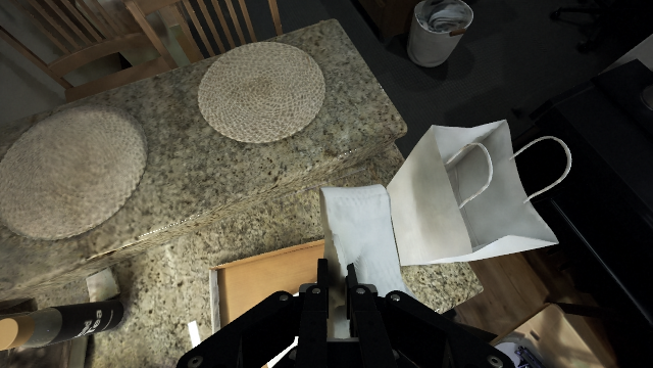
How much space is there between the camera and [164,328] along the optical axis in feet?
2.081

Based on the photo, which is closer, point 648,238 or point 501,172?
point 501,172

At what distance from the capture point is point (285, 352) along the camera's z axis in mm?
585

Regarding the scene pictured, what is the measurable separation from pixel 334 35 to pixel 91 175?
82.0cm

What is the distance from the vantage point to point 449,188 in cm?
41.5

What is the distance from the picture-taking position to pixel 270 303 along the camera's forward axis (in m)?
0.129

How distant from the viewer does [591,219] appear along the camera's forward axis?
1.092 metres

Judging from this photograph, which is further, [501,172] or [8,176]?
[8,176]

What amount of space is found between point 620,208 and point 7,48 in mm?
2473

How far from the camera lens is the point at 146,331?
0.632 m

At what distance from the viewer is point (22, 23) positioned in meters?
1.123

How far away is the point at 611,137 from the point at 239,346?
1422 millimetres

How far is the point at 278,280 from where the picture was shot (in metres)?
0.672

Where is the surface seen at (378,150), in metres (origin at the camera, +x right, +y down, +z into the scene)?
(0.162, -0.104, 0.779)

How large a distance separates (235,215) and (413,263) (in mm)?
511

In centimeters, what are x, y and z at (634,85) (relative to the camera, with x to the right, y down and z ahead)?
(122.1, -39.1, 98.3)

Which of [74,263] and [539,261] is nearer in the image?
[74,263]
